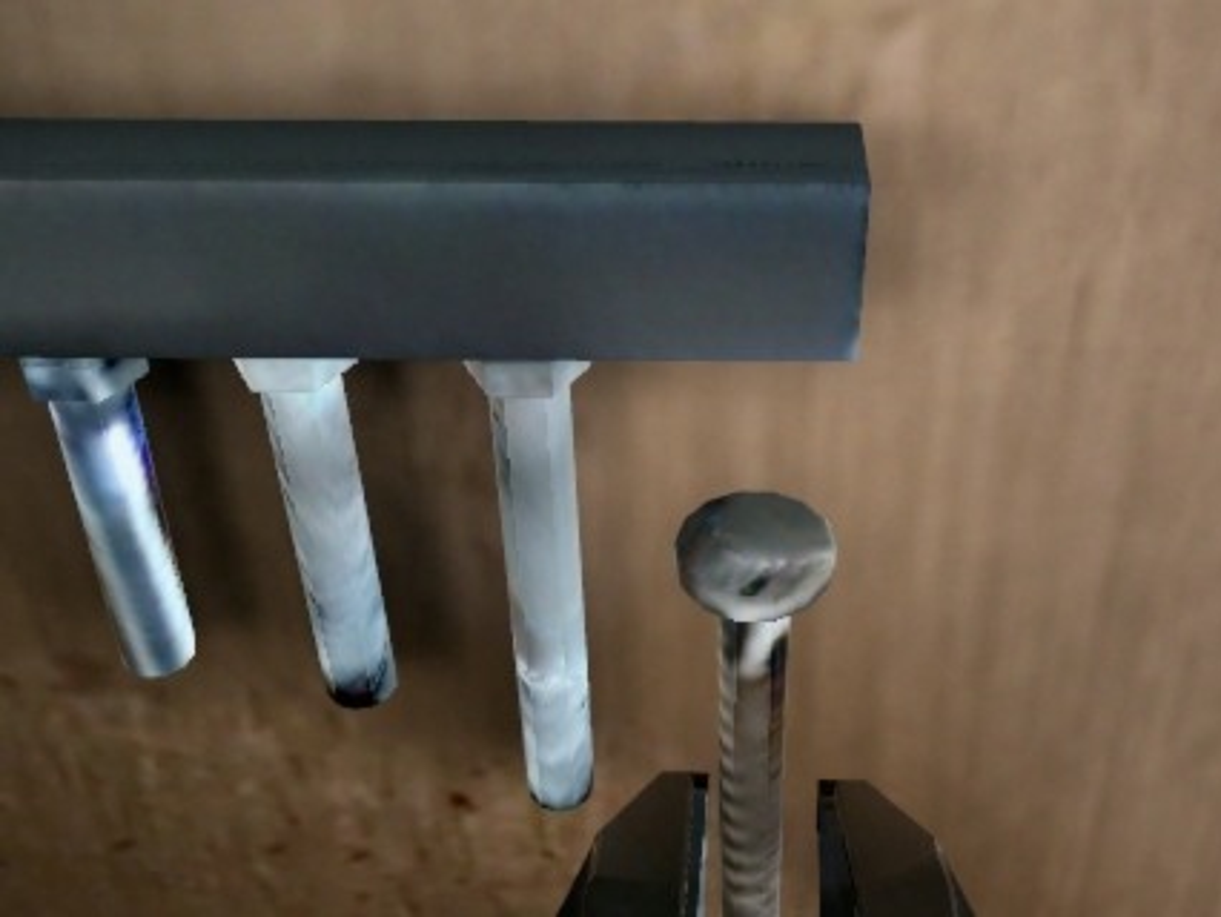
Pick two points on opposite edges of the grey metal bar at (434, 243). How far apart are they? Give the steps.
True size ≈ 2.0 cm
Endpoints: (434, 360), (435, 120)
Size in the image = sqrt((435 - 434)^2 + (360 - 120)^2) = 240 px
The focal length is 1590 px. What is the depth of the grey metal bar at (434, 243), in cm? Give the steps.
Depth = focal length * true size / size in the image = 1590 * 2.0 / 240 = 13.2 cm
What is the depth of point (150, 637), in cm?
16.3
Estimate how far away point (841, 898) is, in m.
0.12
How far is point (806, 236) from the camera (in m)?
0.13
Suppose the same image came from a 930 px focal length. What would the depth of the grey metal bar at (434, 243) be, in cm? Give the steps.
Depth = focal length * true size / size in the image = 930 * 2.0 / 240 = 7.8 cm
